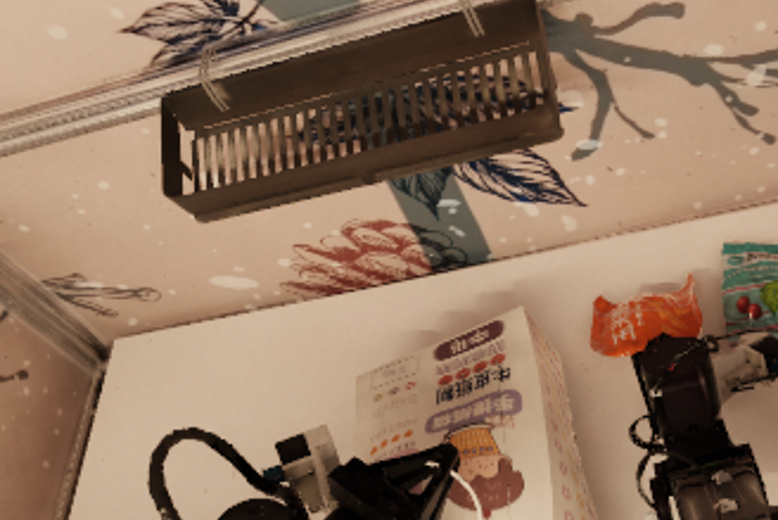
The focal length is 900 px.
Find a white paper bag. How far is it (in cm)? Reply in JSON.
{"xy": [525, 362], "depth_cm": 90.8}
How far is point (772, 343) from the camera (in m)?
0.885
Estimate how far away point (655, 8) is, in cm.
90.7
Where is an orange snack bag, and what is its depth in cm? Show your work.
Location: (655, 319)
Endpoints: (590, 331), (696, 305)
Span in the image = sqrt((696 - 590)**2 + (331 - 305)**2) = 109 px
Actual span ~ 12.2 cm
Distance from the camera = focal length * actual span / span in the image = 900 * 12.2 / 109 = 100.7 cm
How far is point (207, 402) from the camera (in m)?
1.209
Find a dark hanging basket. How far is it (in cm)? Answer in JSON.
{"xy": [492, 138], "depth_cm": 82.2}
